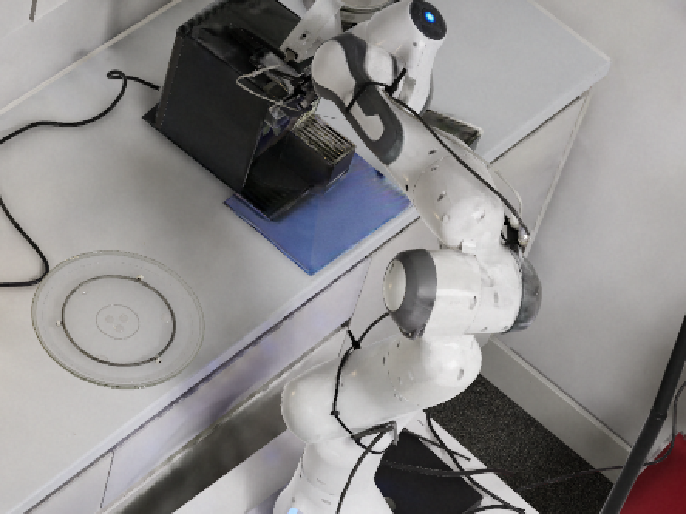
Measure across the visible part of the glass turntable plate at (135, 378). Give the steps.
Real size ≈ 26.6 cm
Edge pixels: (32, 319), (203, 319)
Size in the image = 203 − 32 = 171 px
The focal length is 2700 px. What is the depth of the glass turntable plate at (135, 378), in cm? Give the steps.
Depth = focal length × real size ÷ size in the image = 2700 × 26.6 ÷ 171 = 420.0 cm
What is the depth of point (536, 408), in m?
5.304
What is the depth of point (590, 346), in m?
5.122
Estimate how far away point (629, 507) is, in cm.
452.8
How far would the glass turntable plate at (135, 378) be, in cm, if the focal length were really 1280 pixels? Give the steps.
Depth = focal length × real size ÷ size in the image = 1280 × 26.6 ÷ 171 = 199.1 cm
